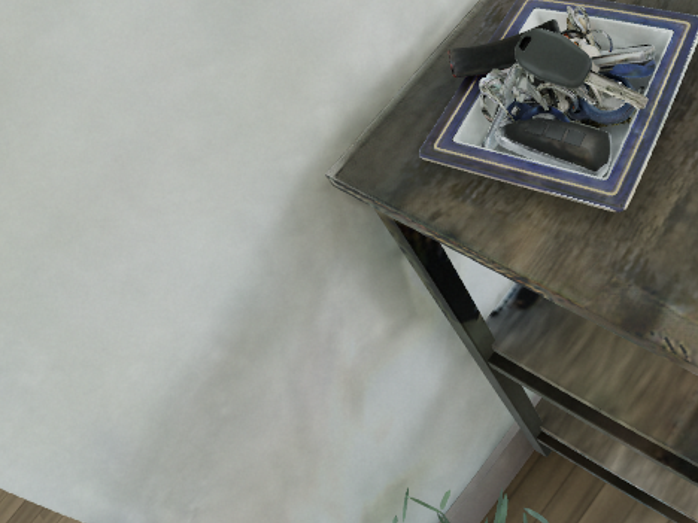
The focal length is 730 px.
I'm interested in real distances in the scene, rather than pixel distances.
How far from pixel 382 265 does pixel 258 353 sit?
132 mm

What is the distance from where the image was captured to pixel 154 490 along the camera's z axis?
0.559 m

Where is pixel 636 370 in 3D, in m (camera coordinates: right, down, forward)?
(0.284, 0.115, 0.691)

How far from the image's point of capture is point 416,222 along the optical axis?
47.1cm

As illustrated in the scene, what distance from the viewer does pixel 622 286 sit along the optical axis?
0.389m

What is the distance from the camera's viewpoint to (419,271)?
2.106 feet

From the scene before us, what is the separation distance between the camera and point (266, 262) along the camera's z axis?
0.528 metres

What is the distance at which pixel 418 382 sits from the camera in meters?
0.760

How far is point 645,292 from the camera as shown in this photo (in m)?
0.381

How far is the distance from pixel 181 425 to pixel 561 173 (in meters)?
0.336

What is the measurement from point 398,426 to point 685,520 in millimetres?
432

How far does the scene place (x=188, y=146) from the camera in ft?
1.432

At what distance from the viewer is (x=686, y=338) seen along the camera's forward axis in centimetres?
35.8

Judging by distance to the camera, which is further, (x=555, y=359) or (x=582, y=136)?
(x=555, y=359)

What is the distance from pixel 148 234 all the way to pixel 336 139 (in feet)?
0.506

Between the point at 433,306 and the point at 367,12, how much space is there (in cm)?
32.0

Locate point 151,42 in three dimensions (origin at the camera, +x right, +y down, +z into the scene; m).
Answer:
(-0.112, -0.120, 0.385)

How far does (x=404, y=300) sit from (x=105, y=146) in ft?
1.136

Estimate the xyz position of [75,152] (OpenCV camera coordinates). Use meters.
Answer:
(-0.153, -0.057, 0.386)
